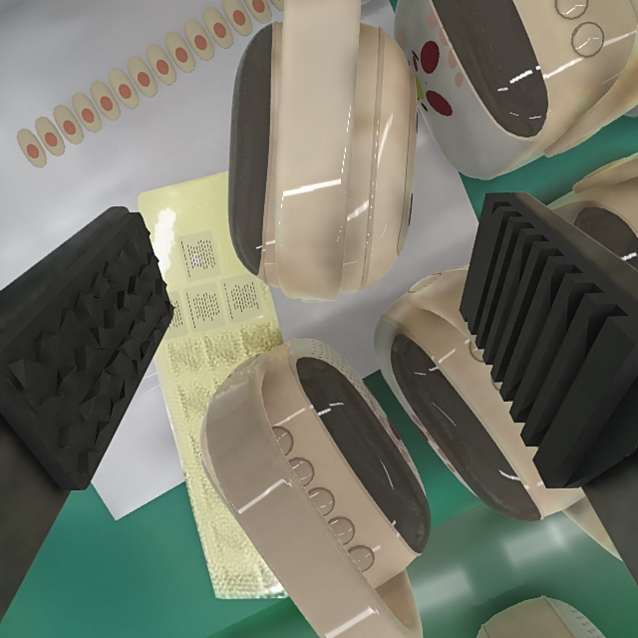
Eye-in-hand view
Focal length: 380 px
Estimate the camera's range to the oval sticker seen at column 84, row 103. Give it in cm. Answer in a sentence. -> From the lens, the oval sticker seen at column 84, row 103 is about 22.1 cm away.
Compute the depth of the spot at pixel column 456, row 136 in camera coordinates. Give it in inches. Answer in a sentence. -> The spot at pixel column 456, row 136 is at a depth of 7.0 in.
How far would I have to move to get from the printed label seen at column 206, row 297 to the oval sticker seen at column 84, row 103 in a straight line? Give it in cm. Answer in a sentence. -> The actual distance between the printed label seen at column 206, row 297 and the oval sticker seen at column 84, row 103 is close to 13.2 cm.
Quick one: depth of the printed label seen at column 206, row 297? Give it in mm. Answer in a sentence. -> The camera is separated from the printed label seen at column 206, row 297 by 222 mm.
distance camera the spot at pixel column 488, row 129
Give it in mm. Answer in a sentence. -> The spot at pixel column 488, row 129 appears at a camera distance of 158 mm.
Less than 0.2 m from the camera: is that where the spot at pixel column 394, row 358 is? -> yes
